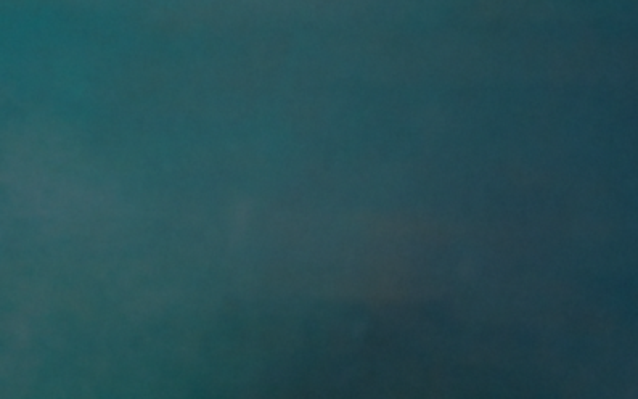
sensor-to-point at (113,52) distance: 0.11m
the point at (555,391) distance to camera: 0.11m
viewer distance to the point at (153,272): 0.11m
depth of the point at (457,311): 0.11m
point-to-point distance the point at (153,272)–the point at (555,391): 0.05m
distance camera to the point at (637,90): 0.11m
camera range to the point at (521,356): 0.11m
